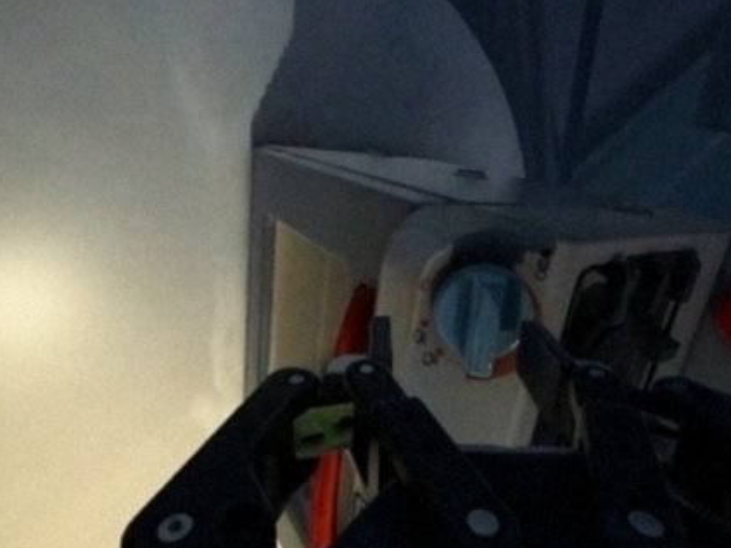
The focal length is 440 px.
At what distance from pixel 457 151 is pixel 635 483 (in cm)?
57.7

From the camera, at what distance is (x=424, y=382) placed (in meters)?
0.20

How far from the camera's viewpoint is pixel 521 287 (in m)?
0.17

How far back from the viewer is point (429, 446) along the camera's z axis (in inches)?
3.28

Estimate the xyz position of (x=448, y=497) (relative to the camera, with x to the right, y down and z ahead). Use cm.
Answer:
(1.4, 3.7, 7.2)

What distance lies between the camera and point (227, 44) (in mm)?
412

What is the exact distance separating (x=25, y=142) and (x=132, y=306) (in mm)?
166

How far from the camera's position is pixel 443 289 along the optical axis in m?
0.18

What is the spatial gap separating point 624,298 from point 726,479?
9.7 centimetres

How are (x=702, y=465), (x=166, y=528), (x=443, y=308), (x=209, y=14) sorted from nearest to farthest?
(x=166, y=528)
(x=702, y=465)
(x=443, y=308)
(x=209, y=14)

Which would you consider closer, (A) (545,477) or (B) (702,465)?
(A) (545,477)

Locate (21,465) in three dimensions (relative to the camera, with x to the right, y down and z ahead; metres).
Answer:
(-0.333, 0.186, 0.437)

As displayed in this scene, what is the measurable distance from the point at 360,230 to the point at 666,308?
7.24 inches

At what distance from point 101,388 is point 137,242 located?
0.510 feet

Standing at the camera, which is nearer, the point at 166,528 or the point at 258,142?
the point at 166,528

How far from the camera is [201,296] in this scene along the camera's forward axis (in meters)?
0.48

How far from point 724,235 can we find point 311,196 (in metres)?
0.27

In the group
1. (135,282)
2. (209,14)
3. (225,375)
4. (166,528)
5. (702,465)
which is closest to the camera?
(166,528)

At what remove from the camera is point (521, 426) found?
0.20 meters

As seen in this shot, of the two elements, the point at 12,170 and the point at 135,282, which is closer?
the point at 12,170

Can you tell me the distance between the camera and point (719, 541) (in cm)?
7.1

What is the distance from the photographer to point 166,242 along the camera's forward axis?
0.44 meters

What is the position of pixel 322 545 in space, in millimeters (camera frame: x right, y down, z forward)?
(-29, 183, 298)
